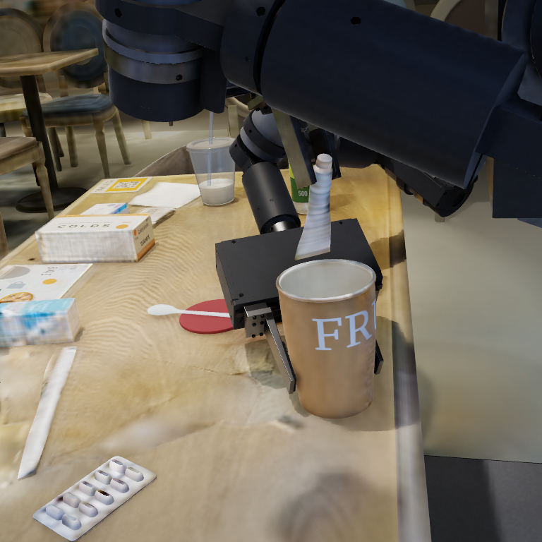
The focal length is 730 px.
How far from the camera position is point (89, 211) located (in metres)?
1.272

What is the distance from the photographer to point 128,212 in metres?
1.294

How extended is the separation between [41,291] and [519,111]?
0.802 metres

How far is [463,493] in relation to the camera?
1122 mm

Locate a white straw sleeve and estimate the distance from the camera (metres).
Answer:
[53,371], 0.798 metres

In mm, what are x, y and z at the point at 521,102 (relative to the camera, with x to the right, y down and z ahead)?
(129, -86, 374)

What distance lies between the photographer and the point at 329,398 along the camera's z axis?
0.663m

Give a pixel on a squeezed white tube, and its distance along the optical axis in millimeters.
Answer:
(317, 233), 645 millimeters

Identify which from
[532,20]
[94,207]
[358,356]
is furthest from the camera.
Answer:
[94,207]

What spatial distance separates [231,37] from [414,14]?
0.095 m

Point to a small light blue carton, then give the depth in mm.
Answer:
(23, 321), 856 mm

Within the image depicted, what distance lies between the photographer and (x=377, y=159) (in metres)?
1.008

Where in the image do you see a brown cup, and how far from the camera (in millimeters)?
(320,341), 634 millimeters

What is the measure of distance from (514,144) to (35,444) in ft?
1.697

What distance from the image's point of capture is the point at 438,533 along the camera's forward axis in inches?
41.36

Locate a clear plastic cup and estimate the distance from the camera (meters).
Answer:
(221, 188), 1.299 meters

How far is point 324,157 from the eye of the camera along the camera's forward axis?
0.602 m

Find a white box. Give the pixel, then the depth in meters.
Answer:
(125, 243), 1.078 meters

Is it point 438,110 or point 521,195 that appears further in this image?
point 521,195

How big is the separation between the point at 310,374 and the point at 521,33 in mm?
329

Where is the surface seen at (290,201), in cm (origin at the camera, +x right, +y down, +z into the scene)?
(2.1, -7.7, 80.5)

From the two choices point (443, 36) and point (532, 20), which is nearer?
point (443, 36)

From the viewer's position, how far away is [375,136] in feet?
1.215
